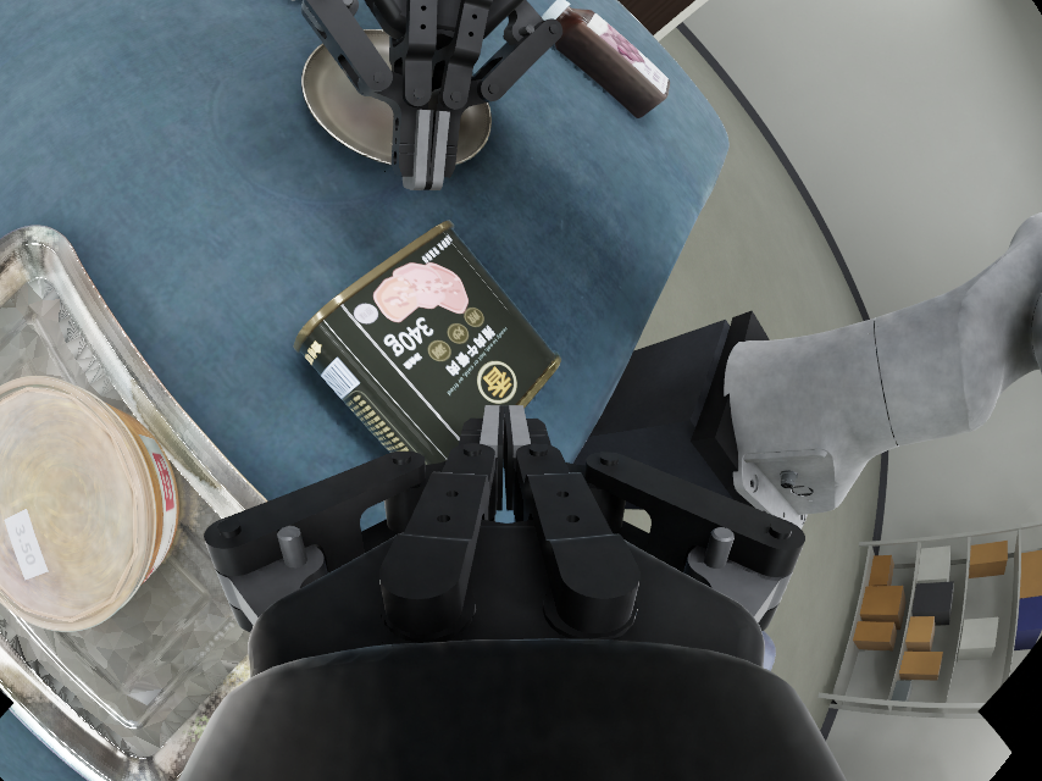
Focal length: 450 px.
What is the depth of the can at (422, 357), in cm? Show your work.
Real size ≈ 9.0 cm
Edges: (354, 413), (504, 291)
Apparent size = √((504 − 354)² + (413 − 291)²) = 193 px
Distance from the camera = focal length × real size / apparent size = 450 × 9.0 / 193 = 21.0 cm
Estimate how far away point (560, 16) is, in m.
0.360
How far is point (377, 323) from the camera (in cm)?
17.7
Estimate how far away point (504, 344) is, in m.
0.206
